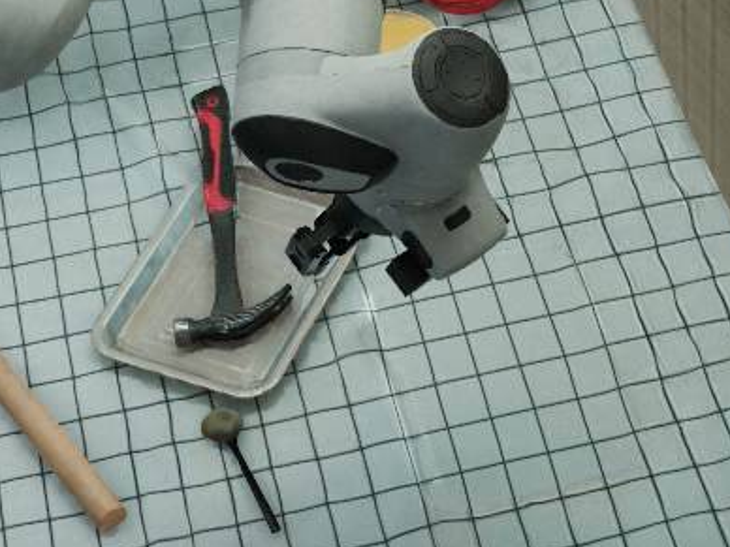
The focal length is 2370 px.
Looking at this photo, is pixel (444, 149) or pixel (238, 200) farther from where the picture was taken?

pixel (238, 200)

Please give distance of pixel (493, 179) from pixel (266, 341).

~0.3 meters

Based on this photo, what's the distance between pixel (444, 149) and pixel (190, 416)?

~0.5 meters

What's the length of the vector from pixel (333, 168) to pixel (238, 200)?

~0.6 meters

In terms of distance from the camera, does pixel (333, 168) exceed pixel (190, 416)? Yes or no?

no

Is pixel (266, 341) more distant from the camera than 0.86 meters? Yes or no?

yes

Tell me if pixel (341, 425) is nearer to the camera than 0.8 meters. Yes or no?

no

